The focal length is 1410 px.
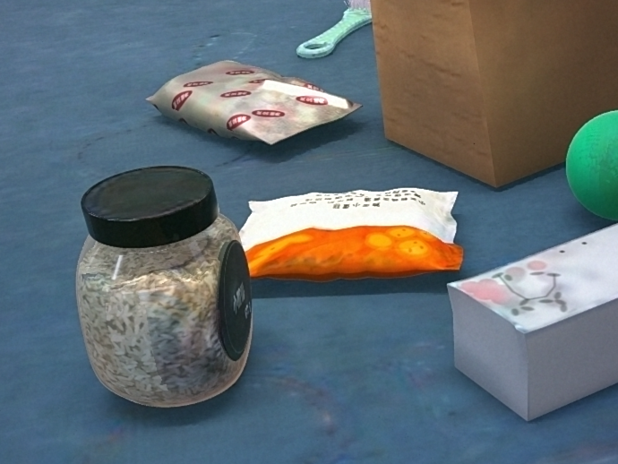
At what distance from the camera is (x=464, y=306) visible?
66.5 centimetres

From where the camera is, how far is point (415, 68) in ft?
2.95

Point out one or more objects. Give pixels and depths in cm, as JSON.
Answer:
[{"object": "mint green hairbrush", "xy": [361, 18], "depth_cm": 121.5}, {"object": "jar", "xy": [174, 330], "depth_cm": 64.8}, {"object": "white orange packet", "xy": [278, 247], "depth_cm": 78.4}, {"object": "long white box", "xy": [579, 316], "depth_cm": 63.3}]

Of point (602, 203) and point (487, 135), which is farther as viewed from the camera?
point (487, 135)

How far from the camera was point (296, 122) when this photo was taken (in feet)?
3.19

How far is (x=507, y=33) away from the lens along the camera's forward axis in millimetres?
837

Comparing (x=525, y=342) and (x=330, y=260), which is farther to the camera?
(x=330, y=260)

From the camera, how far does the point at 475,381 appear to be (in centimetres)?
67.5

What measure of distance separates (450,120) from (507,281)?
237mm

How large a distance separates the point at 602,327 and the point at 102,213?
9.24 inches

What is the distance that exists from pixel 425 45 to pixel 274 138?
0.436 feet

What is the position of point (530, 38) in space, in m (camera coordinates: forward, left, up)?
(0.845, -0.132, 0.116)

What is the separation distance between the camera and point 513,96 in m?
0.85

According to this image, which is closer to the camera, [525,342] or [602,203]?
[525,342]

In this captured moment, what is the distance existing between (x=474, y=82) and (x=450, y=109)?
0.122ft

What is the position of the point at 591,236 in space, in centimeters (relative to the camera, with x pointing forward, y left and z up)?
(69.9, -13.9, -0.2)

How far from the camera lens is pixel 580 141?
2.609ft

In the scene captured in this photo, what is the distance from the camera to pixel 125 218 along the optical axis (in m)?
0.65
